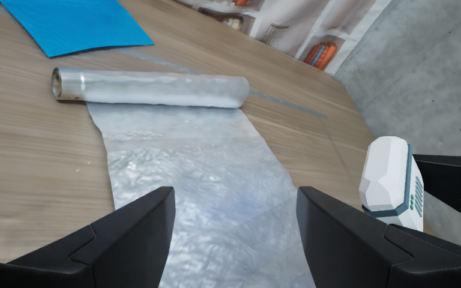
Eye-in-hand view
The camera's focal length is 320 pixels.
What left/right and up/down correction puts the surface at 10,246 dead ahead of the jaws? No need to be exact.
0.20 metres left and 0.13 metres down.

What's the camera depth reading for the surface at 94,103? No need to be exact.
0.44 metres.

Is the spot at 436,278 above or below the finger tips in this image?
Below.

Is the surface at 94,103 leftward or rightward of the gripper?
Left.

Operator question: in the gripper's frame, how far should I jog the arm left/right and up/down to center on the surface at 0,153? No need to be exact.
0.24 metres left and 0.06 metres down.

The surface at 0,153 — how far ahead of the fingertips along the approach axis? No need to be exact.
0.22 metres.

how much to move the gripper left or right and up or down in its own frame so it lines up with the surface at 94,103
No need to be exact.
0.19 metres left and 0.03 metres down.

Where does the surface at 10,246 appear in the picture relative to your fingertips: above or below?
Below.

